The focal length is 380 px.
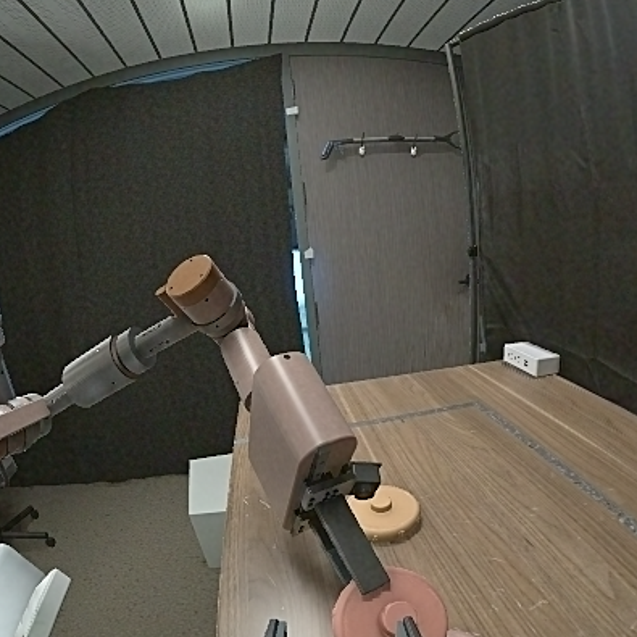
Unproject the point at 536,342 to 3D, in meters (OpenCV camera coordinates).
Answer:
(0.560, 0.046, 0.862)

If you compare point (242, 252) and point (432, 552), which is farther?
point (242, 252)

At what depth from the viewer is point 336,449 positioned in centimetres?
23.2

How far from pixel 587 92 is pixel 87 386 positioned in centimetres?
97.3

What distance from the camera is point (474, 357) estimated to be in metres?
1.006

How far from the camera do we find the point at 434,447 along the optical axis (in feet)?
1.766

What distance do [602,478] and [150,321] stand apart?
1.946 m

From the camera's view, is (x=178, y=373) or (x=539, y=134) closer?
(x=539, y=134)

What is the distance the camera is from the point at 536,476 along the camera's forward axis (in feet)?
1.377

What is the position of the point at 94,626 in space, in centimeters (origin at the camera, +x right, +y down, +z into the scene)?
(-88.1, 112.5, 90.5)

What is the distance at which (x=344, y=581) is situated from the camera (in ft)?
0.720

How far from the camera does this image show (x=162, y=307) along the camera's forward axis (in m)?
1.853

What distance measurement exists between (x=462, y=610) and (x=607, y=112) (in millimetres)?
824

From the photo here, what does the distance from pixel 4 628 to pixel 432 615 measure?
0.480 meters

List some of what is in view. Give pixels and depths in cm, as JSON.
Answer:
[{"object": "white power socket box", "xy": [537, 368], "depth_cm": 75.7}]

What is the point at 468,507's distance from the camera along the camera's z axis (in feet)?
1.273

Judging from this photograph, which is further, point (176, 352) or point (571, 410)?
point (176, 352)

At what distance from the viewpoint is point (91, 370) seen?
370 millimetres
